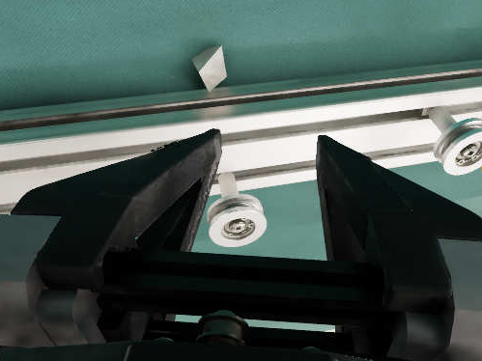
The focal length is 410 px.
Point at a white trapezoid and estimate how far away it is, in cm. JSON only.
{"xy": [211, 72], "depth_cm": 21.8}
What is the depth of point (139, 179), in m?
0.099
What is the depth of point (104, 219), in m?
0.083
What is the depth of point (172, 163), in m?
0.113
